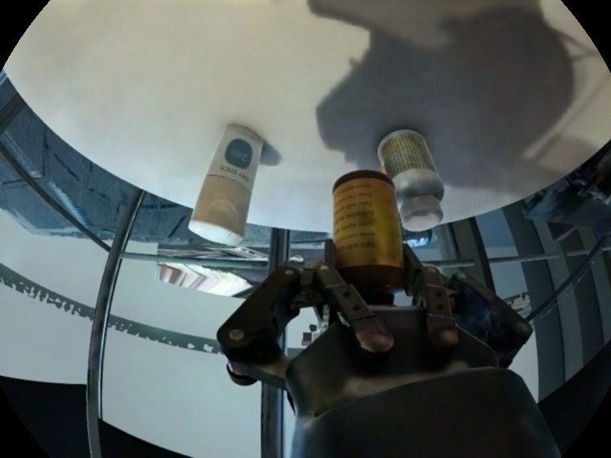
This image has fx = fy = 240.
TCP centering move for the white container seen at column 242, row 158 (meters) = left by 0.106, up by 0.062
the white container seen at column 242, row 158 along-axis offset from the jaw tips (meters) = 0.053
